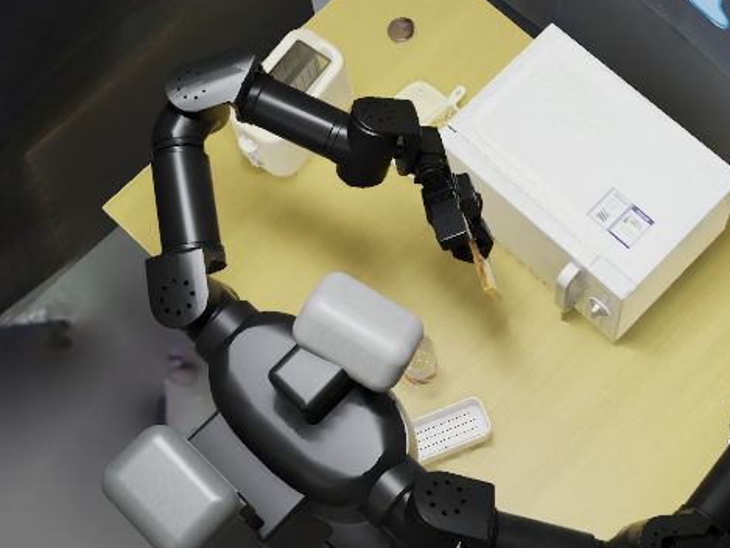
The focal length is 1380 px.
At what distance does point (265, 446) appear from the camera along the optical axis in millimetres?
1837

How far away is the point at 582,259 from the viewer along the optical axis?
224.9 centimetres

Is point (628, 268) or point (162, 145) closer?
point (162, 145)

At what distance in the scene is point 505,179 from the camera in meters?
2.311

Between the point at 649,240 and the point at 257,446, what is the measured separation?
78.0cm

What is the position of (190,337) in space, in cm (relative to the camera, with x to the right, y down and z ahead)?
(-24.2, 8.8, 194.7)

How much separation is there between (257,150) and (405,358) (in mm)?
908

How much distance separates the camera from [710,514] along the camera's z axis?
6.094 ft

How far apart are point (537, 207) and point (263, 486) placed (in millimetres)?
724

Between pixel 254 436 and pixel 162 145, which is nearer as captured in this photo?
pixel 254 436

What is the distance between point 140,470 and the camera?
1676 mm

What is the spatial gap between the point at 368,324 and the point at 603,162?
0.726 metres

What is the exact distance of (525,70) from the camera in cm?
237.3

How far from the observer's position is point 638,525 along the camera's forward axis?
6.002ft

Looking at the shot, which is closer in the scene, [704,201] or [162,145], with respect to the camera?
[162,145]

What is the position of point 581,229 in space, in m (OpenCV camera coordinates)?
(0.357, -0.073, 2.264)

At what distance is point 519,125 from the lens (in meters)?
2.339
